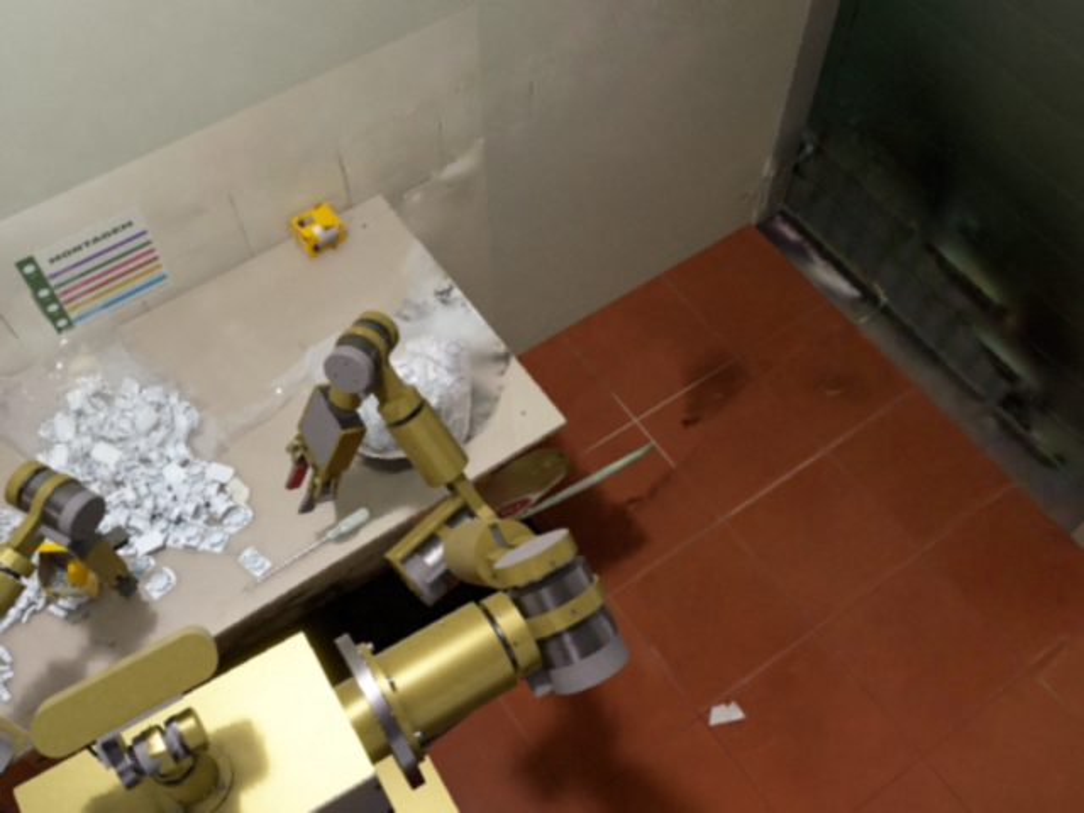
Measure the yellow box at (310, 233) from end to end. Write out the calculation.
Physical size ≈ 8.9 cm
Edges: (296, 241), (338, 220)
Size in the image = √((338 − 296)² + (241 − 220)²) = 47 px
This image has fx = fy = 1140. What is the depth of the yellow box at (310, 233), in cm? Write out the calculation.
Depth = focal length × physical size ÷ size in the image = 1140 × 8.9 ÷ 47 = 215.9 cm
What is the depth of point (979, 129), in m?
2.444
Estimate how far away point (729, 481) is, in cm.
277.0
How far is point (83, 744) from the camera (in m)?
0.927
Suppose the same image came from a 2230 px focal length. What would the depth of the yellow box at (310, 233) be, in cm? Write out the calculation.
Depth = focal length × physical size ÷ size in the image = 2230 × 8.9 ÷ 47 = 422.3 cm
